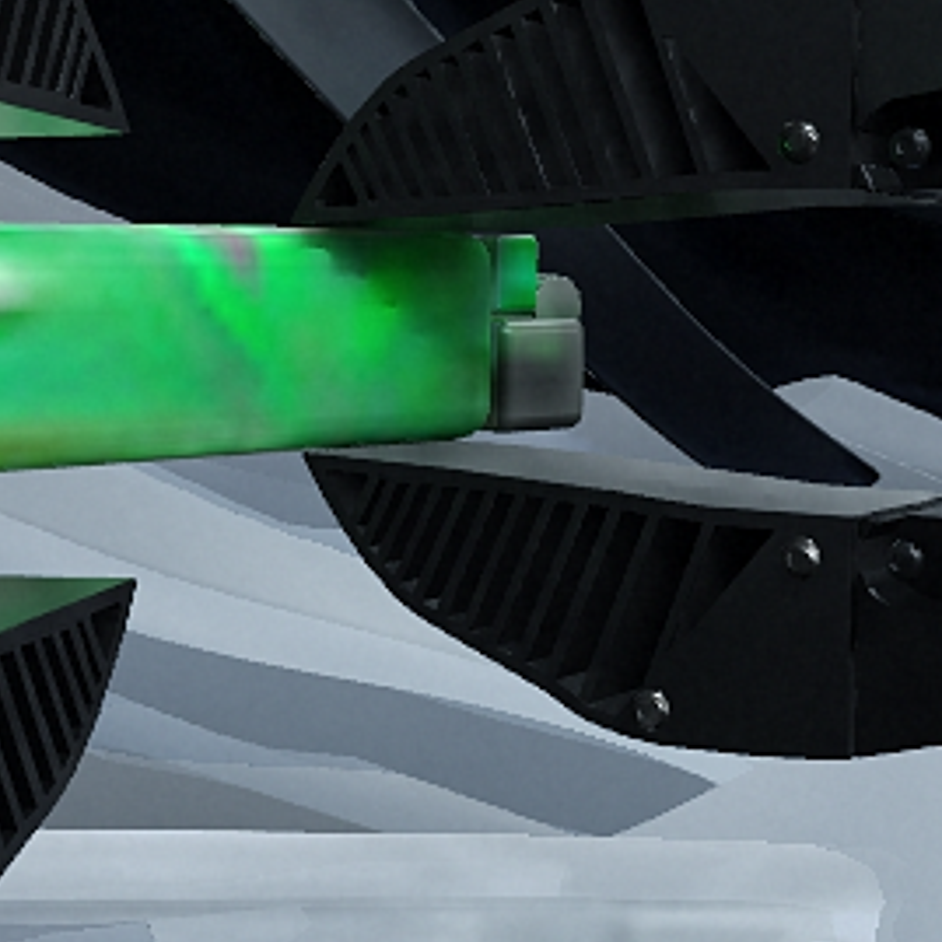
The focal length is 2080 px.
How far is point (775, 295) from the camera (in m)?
0.381
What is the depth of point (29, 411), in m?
0.190
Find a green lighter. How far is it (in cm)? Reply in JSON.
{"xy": [302, 337], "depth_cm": 21.0}
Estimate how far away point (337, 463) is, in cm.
21.0
